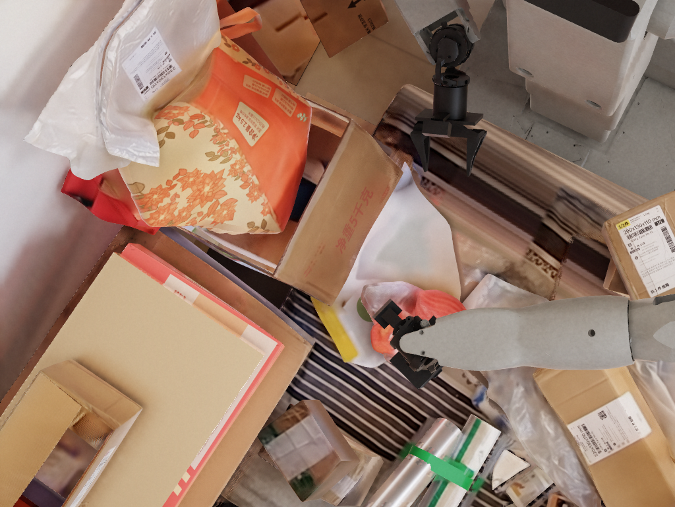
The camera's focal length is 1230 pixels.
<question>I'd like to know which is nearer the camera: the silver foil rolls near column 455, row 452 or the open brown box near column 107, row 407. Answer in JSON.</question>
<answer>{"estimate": "open brown box"}</answer>
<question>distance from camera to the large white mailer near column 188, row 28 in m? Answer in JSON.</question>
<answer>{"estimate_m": 1.85}</answer>
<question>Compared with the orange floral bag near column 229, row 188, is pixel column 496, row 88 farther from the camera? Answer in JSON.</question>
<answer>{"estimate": true}</answer>
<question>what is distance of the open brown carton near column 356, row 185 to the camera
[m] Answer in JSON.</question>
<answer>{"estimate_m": 2.06}</answer>
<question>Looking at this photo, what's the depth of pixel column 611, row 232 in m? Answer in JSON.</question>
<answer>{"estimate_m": 1.95}</answer>
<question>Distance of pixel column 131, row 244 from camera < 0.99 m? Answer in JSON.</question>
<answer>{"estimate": false}</answer>
